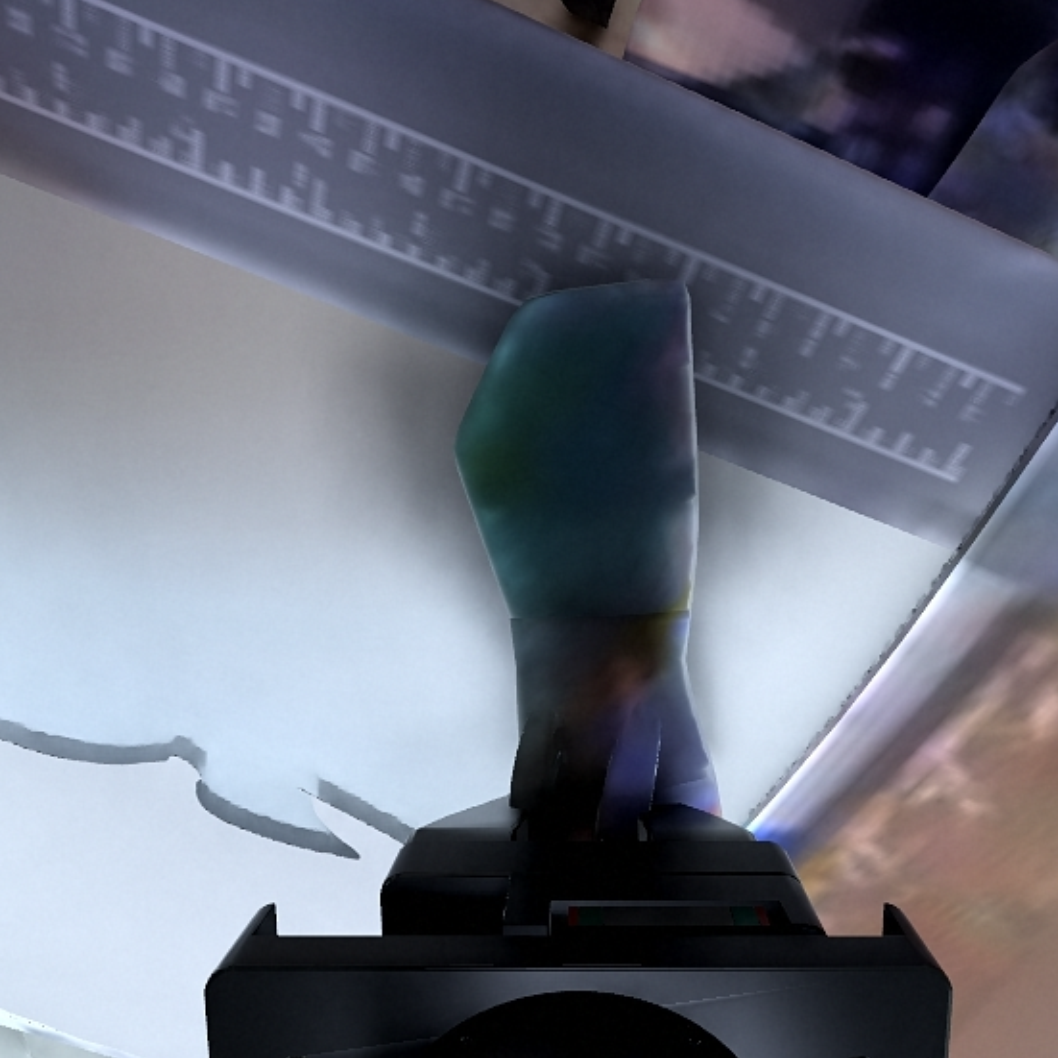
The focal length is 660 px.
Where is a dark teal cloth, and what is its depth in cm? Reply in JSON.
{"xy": [584, 400], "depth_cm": 14.4}
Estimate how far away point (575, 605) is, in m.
0.165
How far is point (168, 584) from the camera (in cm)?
19.7
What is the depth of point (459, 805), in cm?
23.4
